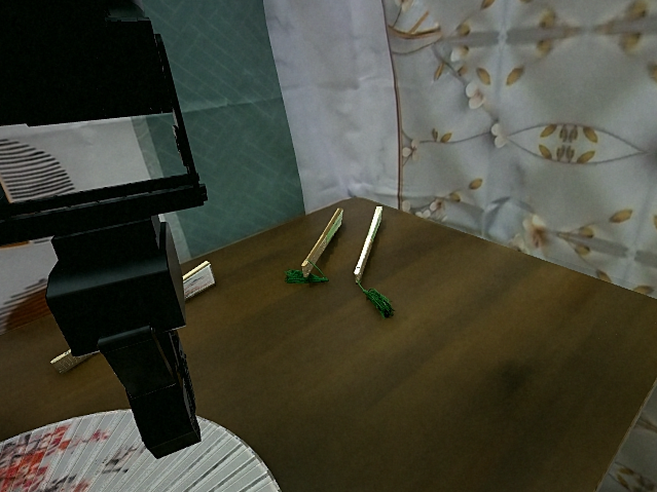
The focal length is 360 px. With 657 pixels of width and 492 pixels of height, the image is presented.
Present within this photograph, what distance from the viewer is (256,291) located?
0.548 m

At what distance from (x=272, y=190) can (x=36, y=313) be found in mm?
406

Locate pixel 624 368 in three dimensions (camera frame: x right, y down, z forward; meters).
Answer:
(0.294, 0.121, 0.347)

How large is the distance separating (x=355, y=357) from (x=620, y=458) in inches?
20.19

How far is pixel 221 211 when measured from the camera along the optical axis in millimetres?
677

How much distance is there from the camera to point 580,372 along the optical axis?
0.350 m

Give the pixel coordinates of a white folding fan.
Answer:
(193, 277)

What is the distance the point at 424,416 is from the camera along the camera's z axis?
0.335 metres

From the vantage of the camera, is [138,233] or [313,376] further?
[313,376]

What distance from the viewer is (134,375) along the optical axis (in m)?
0.207

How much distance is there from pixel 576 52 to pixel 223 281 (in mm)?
565

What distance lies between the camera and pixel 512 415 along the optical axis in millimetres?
323

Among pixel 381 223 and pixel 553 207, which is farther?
pixel 381 223

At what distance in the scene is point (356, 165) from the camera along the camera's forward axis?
0.814 meters

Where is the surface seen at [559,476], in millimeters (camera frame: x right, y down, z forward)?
(178, 176, 275)

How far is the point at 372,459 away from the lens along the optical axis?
309 mm

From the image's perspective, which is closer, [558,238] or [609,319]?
[609,319]

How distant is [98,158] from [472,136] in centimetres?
56.6

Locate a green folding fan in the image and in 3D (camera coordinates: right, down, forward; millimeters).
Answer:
(379, 303), at (67, 73, 467)
